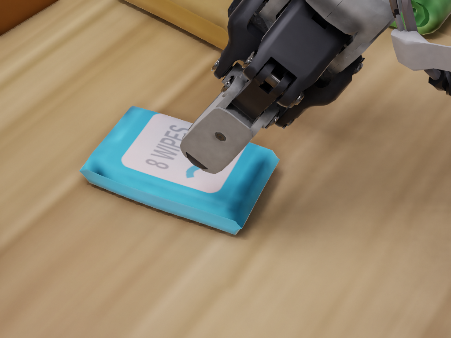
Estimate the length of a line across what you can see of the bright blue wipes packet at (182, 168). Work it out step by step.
Physical size ≈ 8.2 cm
Edges: (101, 141), (260, 194)
Apparent size = √((260 - 101)² + (194 - 141)²) = 168 px
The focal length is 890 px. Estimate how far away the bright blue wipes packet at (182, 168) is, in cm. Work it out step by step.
Distance from the camera = focal length · physical size / apparent size = 890 · 8.2 / 168 = 43.4 cm
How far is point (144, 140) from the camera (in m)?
0.435
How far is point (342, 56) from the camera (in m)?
0.319
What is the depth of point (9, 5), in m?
0.518
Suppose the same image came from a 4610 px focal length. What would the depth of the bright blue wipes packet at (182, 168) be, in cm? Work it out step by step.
Distance from the camera = focal length · physical size / apparent size = 4610 · 8.2 / 168 = 225.0 cm
